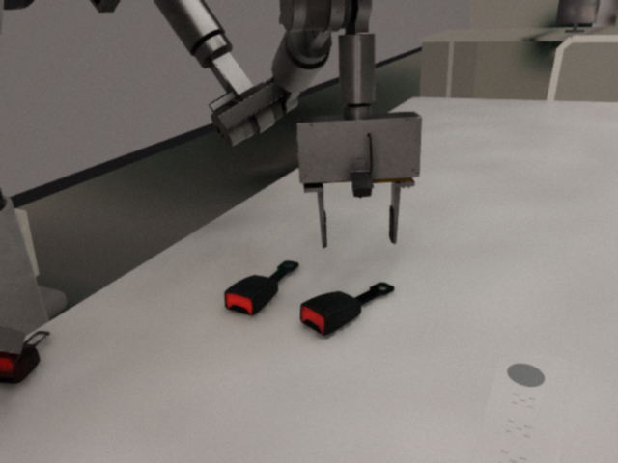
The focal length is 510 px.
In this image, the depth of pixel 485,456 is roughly 47 cm.
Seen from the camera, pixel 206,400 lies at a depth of 56 cm.
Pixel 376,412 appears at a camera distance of 54 cm.
